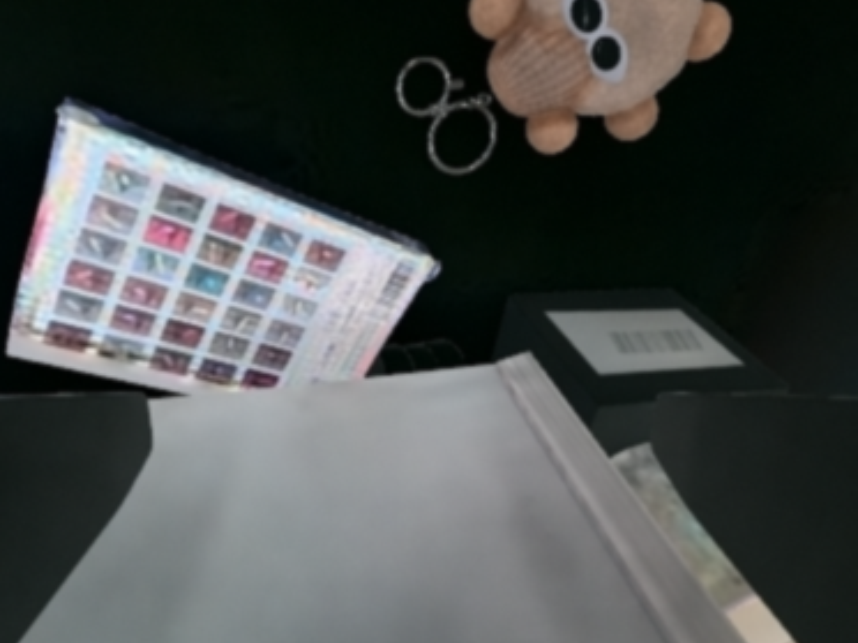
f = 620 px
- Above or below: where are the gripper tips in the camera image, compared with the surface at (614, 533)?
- Above
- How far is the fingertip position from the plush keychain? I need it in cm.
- Approximately 16.4 cm
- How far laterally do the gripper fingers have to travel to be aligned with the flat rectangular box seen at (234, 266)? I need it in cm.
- 6.3 cm to the left
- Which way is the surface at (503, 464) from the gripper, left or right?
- Right
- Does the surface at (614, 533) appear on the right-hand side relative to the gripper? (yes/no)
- Yes
